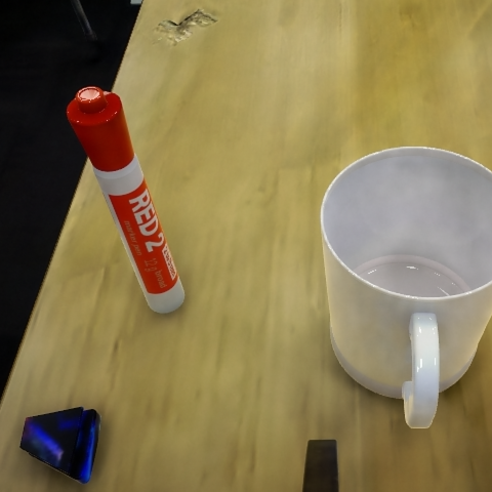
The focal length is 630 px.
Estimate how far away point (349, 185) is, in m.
0.25
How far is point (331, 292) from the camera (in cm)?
23.8
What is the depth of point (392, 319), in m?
0.21
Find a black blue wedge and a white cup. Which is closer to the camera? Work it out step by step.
Black blue wedge: pixel (80, 431), depth ≈ 25.4 cm
White cup: pixel (443, 253), depth ≈ 28.7 cm
Compare the depths: 25.4 < 28.7
Answer: black blue wedge
